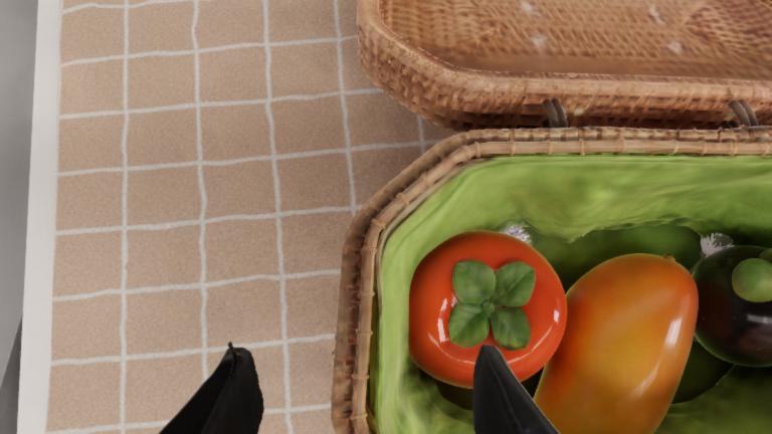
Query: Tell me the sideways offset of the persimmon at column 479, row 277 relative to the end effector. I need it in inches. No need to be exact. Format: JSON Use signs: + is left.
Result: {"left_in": -2}
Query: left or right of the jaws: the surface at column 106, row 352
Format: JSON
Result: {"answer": "left"}
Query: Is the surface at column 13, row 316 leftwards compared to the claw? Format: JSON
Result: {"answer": true}
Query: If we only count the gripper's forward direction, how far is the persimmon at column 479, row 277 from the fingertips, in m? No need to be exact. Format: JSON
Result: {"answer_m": 0.10}
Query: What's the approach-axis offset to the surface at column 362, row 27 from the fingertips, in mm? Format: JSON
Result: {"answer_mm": 164}
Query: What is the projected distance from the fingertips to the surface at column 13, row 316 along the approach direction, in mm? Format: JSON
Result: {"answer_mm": 143}
